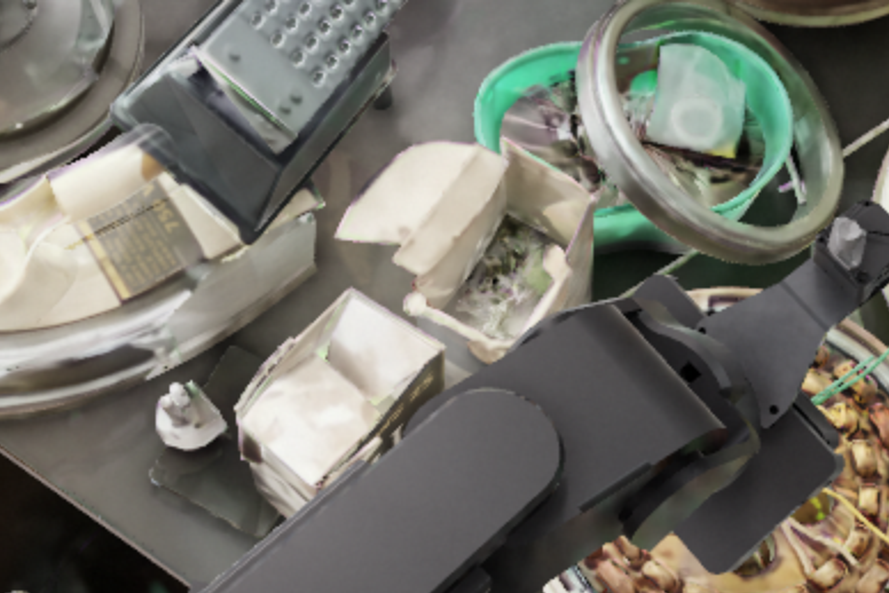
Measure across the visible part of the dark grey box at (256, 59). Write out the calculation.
Physical span ~ 9.5 cm
Endpoints: (207, 11), (340, 141)
Span in pixels = sqrt((340 - 207)**2 + (141 - 11)**2) = 186 px
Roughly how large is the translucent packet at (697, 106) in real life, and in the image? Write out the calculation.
Physical span ~ 5.1 cm
Endpoints: (690, 150), (708, 50)
Span in pixels = sqrt((708 - 690)**2 + (150 - 50)**2) = 102 px
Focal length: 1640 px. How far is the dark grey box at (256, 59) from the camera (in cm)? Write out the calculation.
Distance = focal length * physical span / span in pixels = 1640 * 9.5 / 186 = 83.8 cm
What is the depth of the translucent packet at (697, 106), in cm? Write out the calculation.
Distance = focal length * physical span / span in pixels = 1640 * 5.1 / 102 = 82.0 cm
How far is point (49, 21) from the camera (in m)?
0.88
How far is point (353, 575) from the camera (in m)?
0.47
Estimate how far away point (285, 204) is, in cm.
82.5
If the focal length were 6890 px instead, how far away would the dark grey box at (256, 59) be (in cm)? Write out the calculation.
Distance = focal length * physical span / span in pixels = 6890 * 9.5 / 186 = 351.9 cm
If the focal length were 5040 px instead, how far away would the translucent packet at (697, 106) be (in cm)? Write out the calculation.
Distance = focal length * physical span / span in pixels = 5040 * 5.1 / 102 = 252.0 cm
